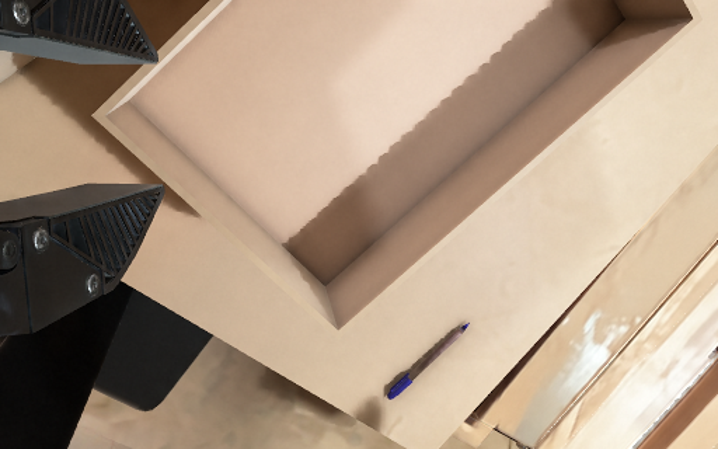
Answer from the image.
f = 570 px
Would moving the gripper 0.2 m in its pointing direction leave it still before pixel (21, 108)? yes
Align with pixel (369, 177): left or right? right
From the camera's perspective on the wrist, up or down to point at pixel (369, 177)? down
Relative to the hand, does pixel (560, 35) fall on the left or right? right
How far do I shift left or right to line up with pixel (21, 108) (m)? 0.251 m left
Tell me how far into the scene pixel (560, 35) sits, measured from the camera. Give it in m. 0.474 m
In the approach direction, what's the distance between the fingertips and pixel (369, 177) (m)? 0.296 m
